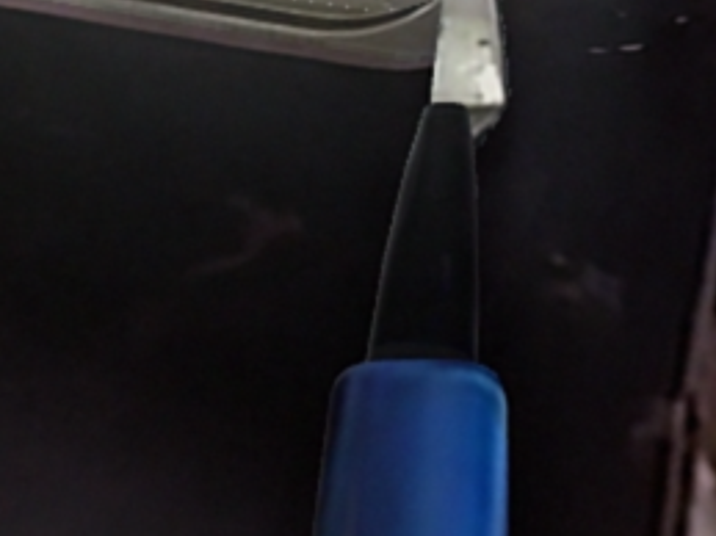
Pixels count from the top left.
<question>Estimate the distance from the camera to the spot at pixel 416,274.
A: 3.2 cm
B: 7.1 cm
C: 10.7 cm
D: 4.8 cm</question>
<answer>C</answer>
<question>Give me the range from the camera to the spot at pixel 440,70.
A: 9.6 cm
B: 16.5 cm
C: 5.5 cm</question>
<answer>B</answer>
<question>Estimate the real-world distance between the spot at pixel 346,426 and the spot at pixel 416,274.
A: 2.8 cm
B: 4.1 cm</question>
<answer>A</answer>
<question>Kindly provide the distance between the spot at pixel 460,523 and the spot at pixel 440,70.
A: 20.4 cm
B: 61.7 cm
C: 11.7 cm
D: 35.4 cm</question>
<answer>C</answer>
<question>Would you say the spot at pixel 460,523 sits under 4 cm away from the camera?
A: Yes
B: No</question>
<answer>B</answer>
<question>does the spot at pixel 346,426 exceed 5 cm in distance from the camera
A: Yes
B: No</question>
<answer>A</answer>
